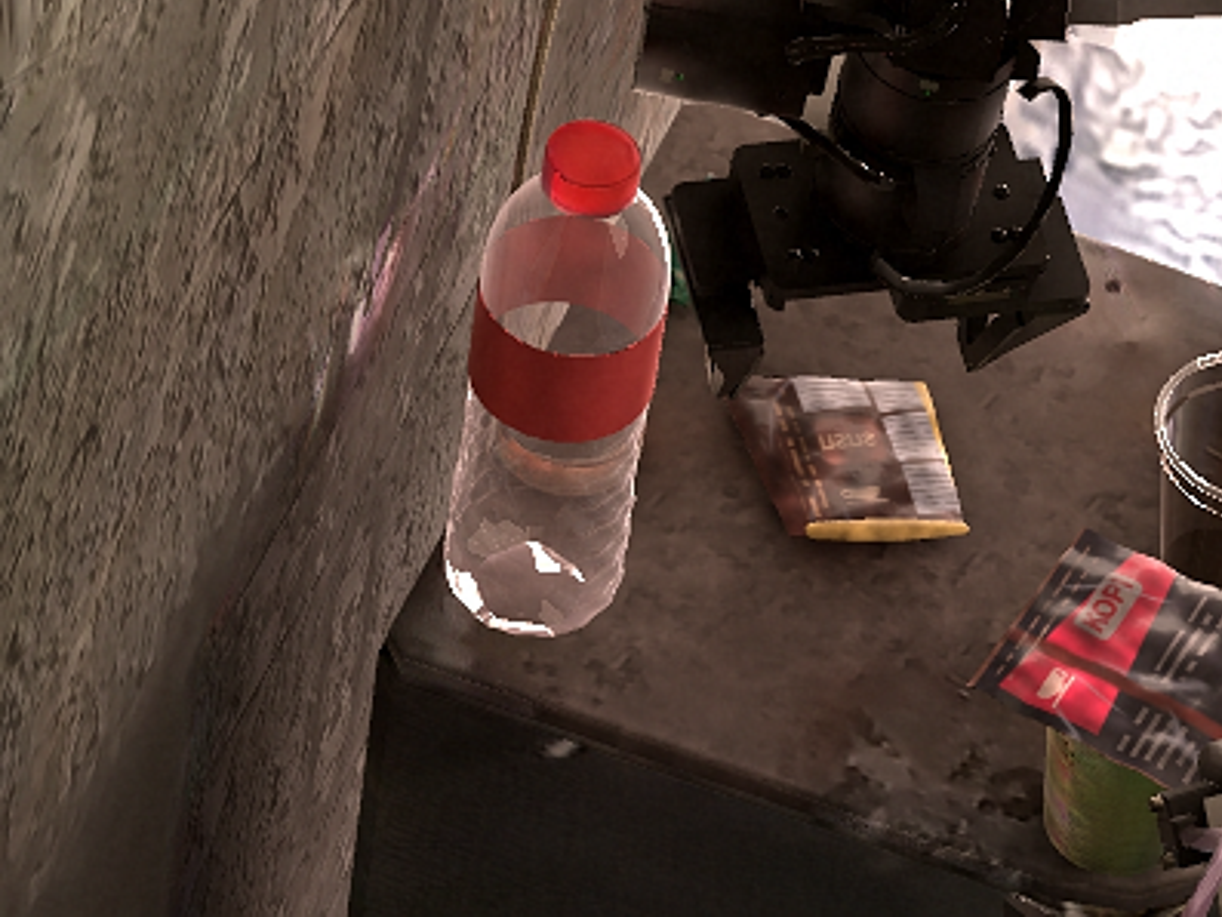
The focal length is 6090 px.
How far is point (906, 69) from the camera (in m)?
2.04
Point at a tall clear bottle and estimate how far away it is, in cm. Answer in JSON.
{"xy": [555, 481], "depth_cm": 209.6}
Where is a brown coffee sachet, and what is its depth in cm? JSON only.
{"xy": [838, 484], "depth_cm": 222.5}
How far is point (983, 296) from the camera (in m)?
2.13
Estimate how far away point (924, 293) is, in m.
2.10
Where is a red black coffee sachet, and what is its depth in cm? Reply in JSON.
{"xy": [1171, 690], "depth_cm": 207.4}
